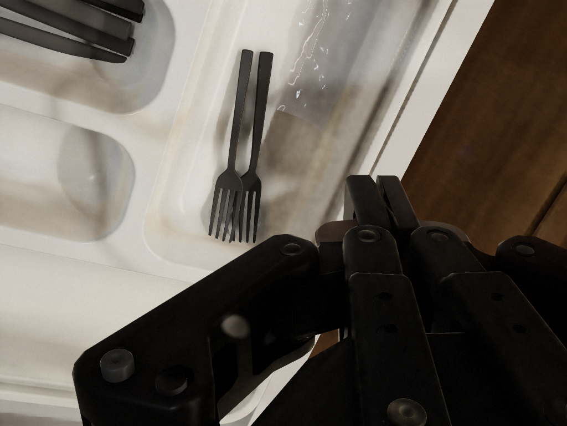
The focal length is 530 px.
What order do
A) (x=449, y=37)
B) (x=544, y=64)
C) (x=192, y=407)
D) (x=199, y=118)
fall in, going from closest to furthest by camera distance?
(x=192, y=407), (x=449, y=37), (x=199, y=118), (x=544, y=64)

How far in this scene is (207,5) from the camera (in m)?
0.21

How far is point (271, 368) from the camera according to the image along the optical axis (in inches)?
4.74

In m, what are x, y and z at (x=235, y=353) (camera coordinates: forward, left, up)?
(0.107, 0.010, -0.028)

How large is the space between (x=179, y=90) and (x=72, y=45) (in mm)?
58

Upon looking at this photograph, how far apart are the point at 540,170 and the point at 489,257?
25.6 centimetres

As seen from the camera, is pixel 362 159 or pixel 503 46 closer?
pixel 362 159

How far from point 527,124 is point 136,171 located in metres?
0.28

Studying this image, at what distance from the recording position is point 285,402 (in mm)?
83

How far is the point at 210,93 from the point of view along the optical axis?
0.27m

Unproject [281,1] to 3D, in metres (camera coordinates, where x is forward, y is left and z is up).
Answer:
(0.255, 0.001, 0.101)

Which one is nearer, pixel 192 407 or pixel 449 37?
pixel 192 407

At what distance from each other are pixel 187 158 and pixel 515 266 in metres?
0.20

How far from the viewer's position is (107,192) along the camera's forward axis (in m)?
0.27

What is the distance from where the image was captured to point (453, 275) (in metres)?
0.10

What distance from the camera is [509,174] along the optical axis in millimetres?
378

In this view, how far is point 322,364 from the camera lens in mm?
91
